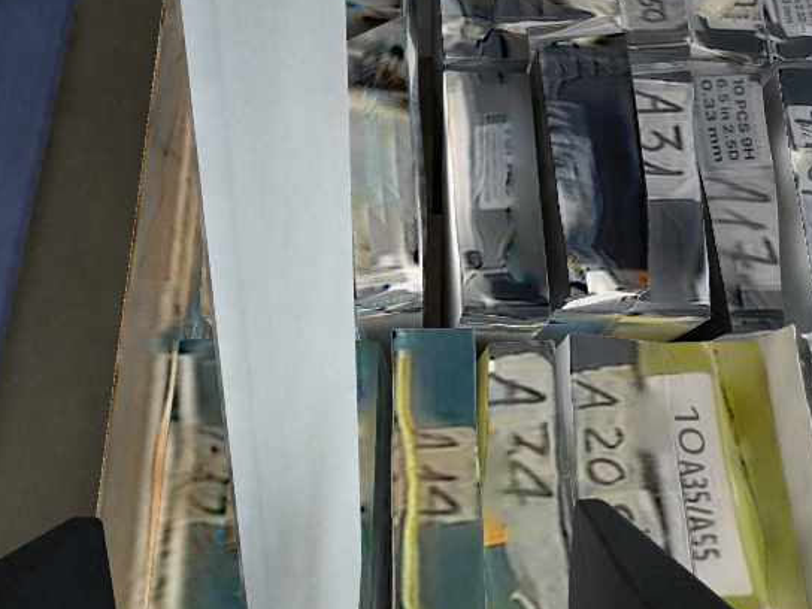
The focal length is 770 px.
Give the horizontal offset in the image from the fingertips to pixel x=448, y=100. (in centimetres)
right by 2 cm

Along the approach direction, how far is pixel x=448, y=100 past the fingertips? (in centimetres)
21 cm

